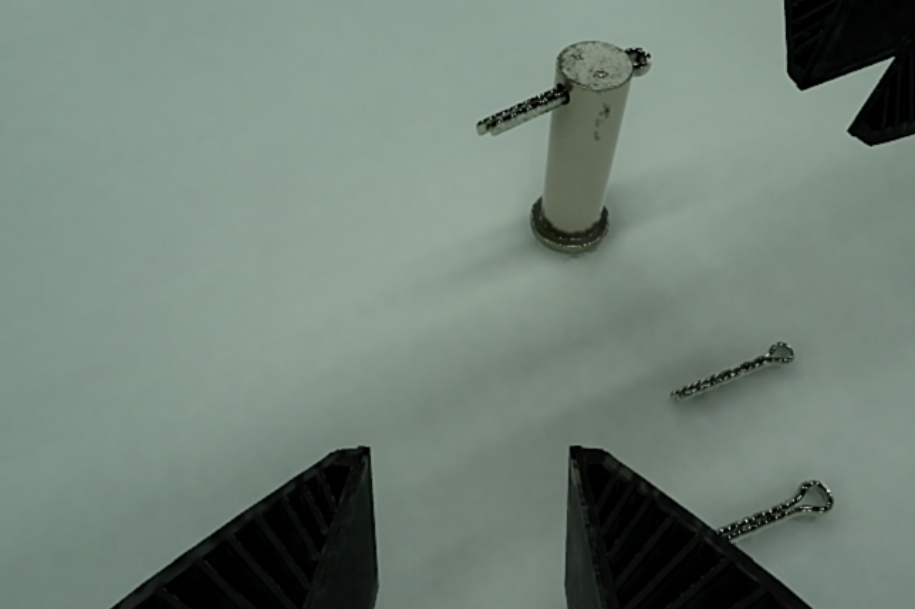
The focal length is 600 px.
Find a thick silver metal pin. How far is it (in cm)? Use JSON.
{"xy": [587, 78], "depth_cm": 14.8}
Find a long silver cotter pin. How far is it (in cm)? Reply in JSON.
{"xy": [536, 105], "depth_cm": 14.9}
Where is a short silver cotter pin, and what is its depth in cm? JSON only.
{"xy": [713, 379], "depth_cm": 17.0}
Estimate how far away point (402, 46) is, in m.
0.262
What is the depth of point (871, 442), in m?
0.162
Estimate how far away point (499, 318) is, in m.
0.184
